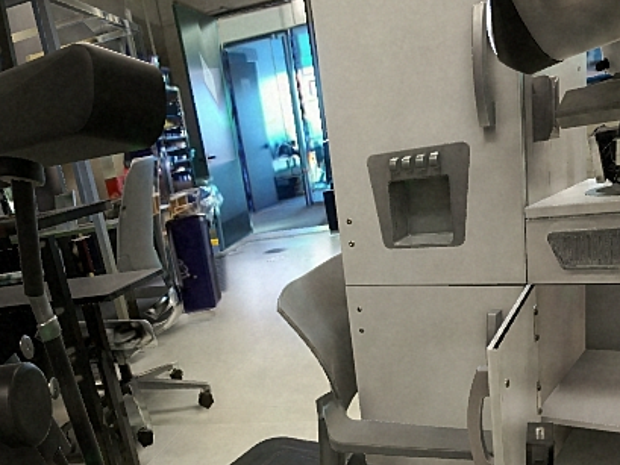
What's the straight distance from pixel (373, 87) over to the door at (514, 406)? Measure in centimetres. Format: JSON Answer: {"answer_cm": 43.3}
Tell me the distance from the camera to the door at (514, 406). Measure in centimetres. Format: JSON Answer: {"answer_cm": 59.5}
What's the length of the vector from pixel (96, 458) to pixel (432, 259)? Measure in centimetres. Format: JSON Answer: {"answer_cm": 59.1}
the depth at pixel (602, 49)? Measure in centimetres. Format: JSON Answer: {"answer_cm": 69.6}
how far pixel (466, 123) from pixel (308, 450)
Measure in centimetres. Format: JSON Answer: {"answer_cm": 92.7}
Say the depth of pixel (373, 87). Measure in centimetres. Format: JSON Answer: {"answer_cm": 81.7}
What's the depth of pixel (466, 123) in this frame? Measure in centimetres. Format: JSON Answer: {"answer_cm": 75.7}
